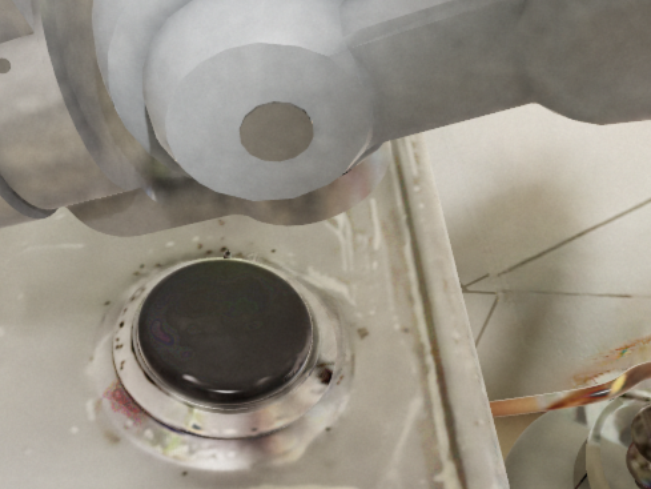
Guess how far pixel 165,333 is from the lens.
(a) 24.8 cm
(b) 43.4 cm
(b) 43.4 cm
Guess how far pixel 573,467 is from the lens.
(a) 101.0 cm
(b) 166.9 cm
(a) 101.0 cm
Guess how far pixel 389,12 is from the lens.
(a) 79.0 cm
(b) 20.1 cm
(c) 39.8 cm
(b) 20.1 cm
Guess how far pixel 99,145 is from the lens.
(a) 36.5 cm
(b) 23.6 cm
(b) 23.6 cm
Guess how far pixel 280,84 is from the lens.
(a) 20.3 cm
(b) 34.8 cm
(a) 20.3 cm
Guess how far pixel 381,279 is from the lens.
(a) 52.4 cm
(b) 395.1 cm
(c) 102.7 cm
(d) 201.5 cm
(a) 52.4 cm
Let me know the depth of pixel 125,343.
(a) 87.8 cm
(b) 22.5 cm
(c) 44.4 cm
(c) 44.4 cm
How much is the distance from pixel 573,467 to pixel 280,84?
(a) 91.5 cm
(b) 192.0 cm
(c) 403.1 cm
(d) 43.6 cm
(a) 91.5 cm
